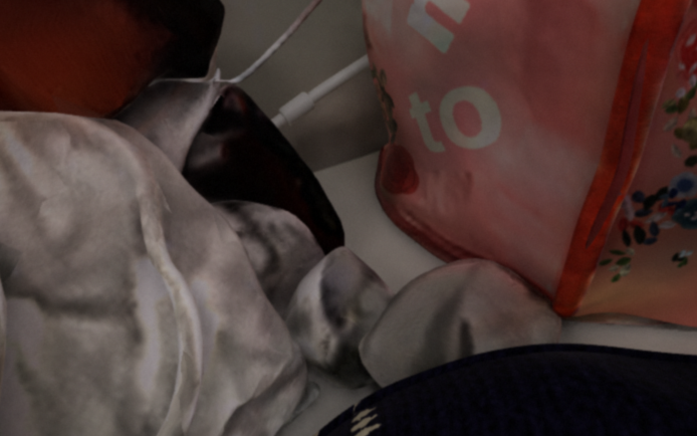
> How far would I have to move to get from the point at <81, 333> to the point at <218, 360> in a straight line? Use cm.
4.2 cm
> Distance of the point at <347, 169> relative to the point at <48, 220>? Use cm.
29.2 cm
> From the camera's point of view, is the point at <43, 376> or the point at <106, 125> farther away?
the point at <106, 125>
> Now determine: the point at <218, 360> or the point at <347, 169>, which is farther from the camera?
the point at <347, 169>
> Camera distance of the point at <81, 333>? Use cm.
13.9 cm
